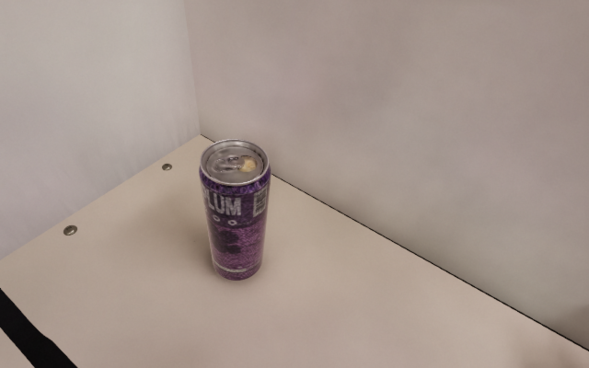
Depth to the surface at (387, 158), please.
[A] 20.0 cm
[B] 33.1 cm

B

Depth to the purple drink can @ (237, 184), please.
[A] 12.2 cm
[B] 6.7 cm
[C] 40.4 cm
[D] 22.2 cm

D

Depth to the surface at (390, 214), please.
[A] 37.5 cm
[B] 87.1 cm
[C] 57.1 cm
[D] 132.8 cm

A

Depth to the surface at (508, 99), please.
[A] 73.0 cm
[B] 41.8 cm
[C] 23.9 cm
[D] 127.7 cm

C

Depth to the surface at (17, 289), please.
[A] 61.4 cm
[B] 43.0 cm
[C] 87.8 cm
[D] 30.1 cm

D

